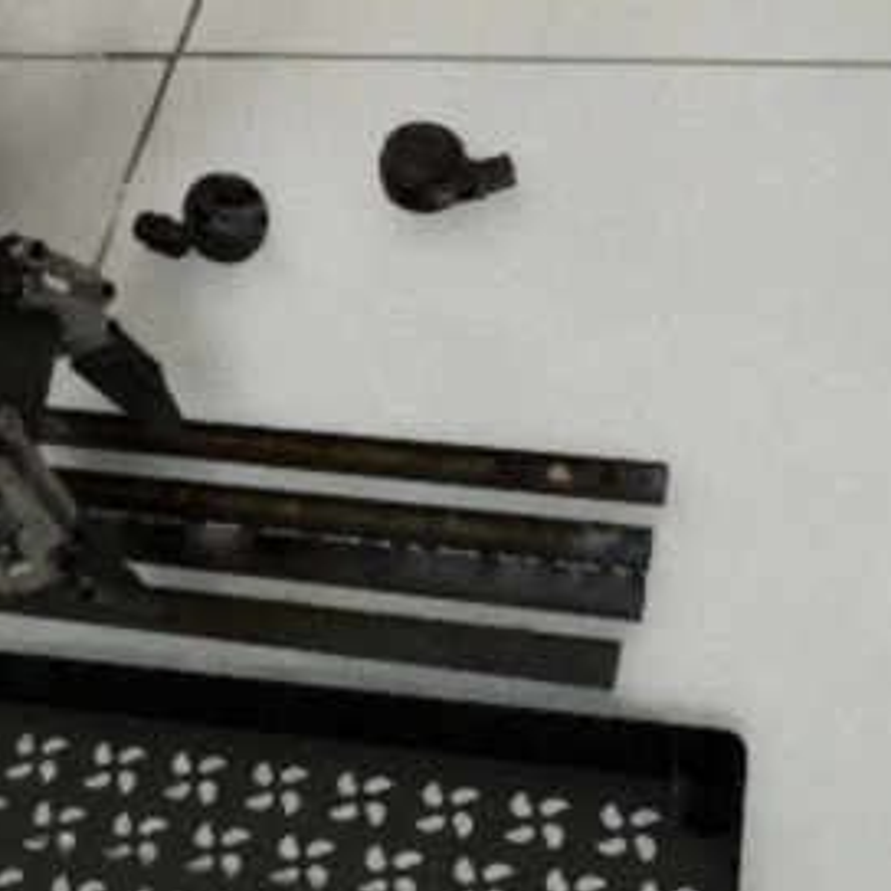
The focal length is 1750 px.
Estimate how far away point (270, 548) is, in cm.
69.3
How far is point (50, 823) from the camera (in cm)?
65.0
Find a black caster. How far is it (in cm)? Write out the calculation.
Location: (443, 181)
Opposite edges: (380, 167), (513, 167)
Span in pixels = 513 - 380 = 133 px
Actual span ≈ 6.1 cm
Depth = focal length * actual span / span in pixels = 1750 * 6.1 / 133 = 80.3 cm
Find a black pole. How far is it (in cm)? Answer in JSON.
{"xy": [99, 430], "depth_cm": 75.1}
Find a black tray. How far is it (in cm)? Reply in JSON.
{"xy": [244, 715], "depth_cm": 65.3}
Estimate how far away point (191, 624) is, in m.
0.681
